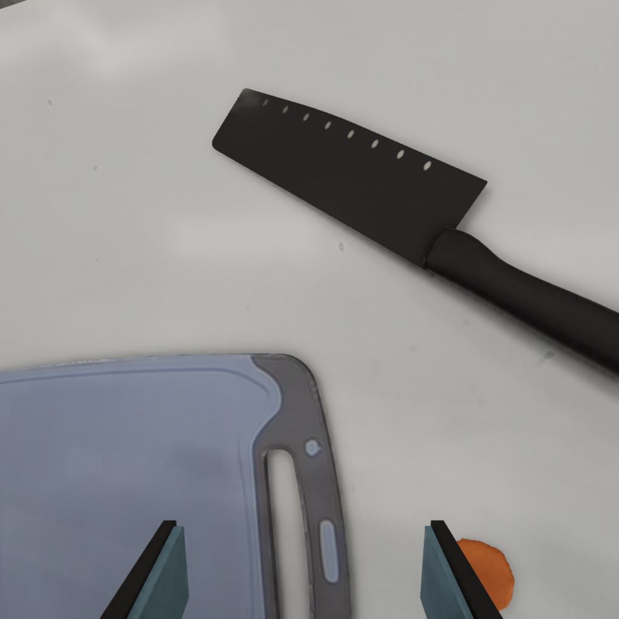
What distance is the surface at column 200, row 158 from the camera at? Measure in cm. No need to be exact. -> 22 cm
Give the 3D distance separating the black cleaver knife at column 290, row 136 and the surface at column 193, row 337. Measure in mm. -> 151 mm
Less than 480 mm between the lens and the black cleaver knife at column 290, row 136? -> yes
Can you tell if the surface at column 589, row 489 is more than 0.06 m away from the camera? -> yes
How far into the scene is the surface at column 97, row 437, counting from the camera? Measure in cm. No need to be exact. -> 23 cm
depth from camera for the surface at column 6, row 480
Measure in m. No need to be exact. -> 0.25 m
